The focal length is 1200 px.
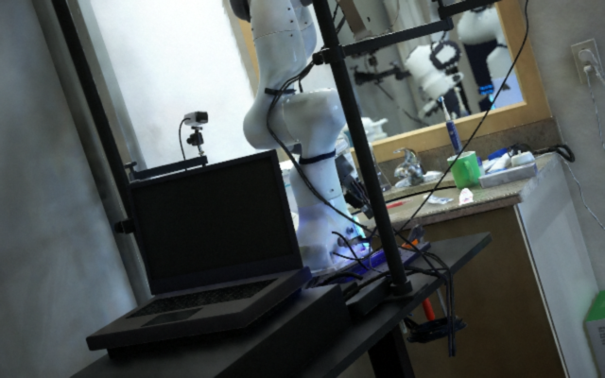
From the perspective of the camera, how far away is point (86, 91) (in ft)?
8.359

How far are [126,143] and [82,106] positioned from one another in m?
0.152

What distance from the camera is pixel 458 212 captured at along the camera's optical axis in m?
2.979

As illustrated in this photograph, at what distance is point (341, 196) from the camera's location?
8.992 ft

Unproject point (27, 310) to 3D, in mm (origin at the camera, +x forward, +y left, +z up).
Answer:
(2795, 640, -283)

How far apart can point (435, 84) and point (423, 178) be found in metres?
0.277

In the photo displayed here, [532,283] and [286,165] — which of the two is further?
[286,165]

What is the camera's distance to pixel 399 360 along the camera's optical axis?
2857mm

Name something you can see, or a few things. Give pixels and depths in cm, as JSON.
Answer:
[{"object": "long white box", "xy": [493, 177], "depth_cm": 306.8}, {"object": "laptop", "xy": [221, 281], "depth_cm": 242.0}]

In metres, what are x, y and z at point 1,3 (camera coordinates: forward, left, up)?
(2.966, 0.745, 0.460)

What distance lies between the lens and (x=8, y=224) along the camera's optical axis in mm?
2805

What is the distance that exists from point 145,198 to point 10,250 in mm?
477

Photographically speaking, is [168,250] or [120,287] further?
[120,287]

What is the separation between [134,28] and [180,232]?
37.94 inches

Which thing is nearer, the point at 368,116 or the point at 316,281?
the point at 316,281

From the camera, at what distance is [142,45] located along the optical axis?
10.678 ft

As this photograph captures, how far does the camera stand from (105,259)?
3101 millimetres

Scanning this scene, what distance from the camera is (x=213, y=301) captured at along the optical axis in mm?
2278
